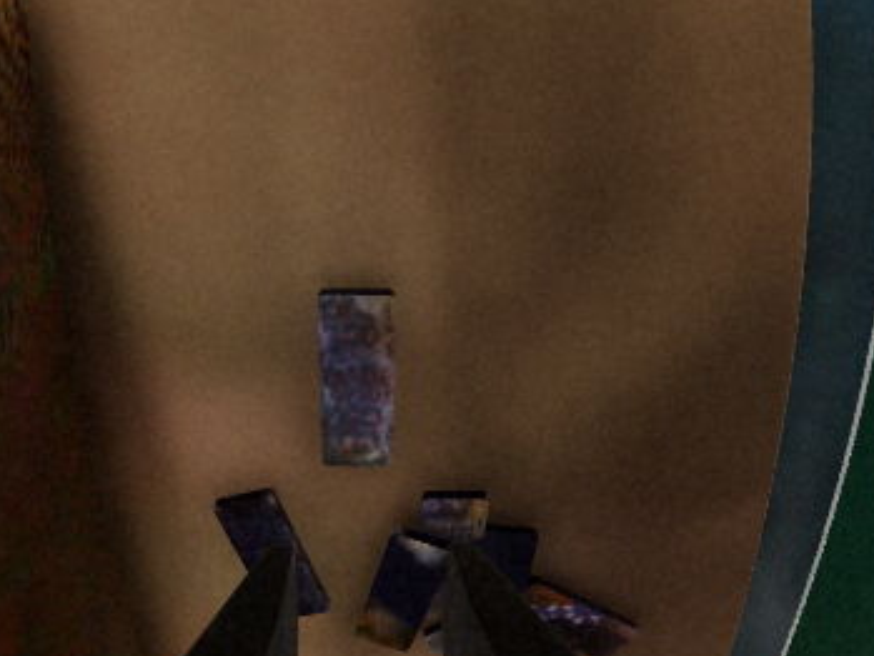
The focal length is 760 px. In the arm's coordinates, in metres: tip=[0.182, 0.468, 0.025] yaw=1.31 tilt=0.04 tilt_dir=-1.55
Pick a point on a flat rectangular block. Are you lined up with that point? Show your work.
Flat rectangular block: at (356, 394)
Where the gripper would land: (373, 464)
Offset right in the picture ~ -0.003 m
Offset up in the picture ~ 0.014 m
Picture right, in the arm's axes = (cos(yaw), sin(yaw)) = (cos(1.31), sin(1.31)) = (0.258, 0.966)
Picture up, in the arm's axes = (-sin(yaw), cos(yaw)) = (-0.966, 0.258)
Move = offset right * picture right + offset up * picture up = -0.003 * (0.258, 0.966) + 0.014 * (-0.966, 0.258) = (-0.014, 0.001) m
Target = tip + move = (0.182, 0.468) + (-0.014, 0.001) = (0.168, 0.469) m
Distance to move = sqrt((-0.014)**2 + 0.001**2) = 0.014 m
Lined up (within 0.02 m)? 0.014 < 0.02, so yes
